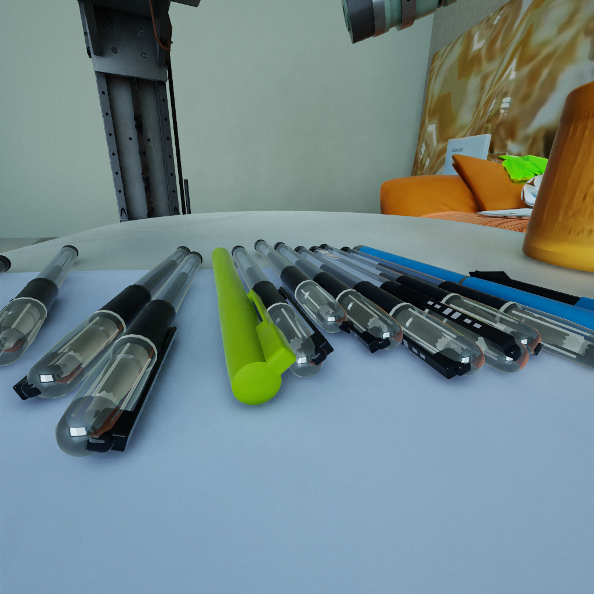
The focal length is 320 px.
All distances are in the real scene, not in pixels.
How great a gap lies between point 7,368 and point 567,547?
0.419 feet

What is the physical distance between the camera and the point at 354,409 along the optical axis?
74mm

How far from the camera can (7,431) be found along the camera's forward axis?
0.066 meters

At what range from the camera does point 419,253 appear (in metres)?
0.253

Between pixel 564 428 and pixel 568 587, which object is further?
pixel 564 428

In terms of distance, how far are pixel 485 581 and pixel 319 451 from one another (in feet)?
0.098

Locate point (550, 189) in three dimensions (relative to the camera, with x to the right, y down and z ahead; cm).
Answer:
(17.4, -7.4, 21.7)

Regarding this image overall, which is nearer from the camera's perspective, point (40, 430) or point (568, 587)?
point (568, 587)

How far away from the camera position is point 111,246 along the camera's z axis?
0.260 m

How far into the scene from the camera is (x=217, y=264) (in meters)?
0.162

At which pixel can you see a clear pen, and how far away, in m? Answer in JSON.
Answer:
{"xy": [45, 294], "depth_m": 0.121}

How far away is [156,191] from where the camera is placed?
2.658 ft

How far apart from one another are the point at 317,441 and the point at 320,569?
23 mm

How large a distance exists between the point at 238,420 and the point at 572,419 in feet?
0.248

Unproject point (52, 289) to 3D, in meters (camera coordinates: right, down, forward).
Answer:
(-0.100, -0.003, 0.130)

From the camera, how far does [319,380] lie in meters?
0.085

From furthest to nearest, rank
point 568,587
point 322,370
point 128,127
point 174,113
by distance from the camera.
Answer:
point 174,113 > point 128,127 > point 322,370 > point 568,587

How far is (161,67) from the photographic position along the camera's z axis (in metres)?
0.684
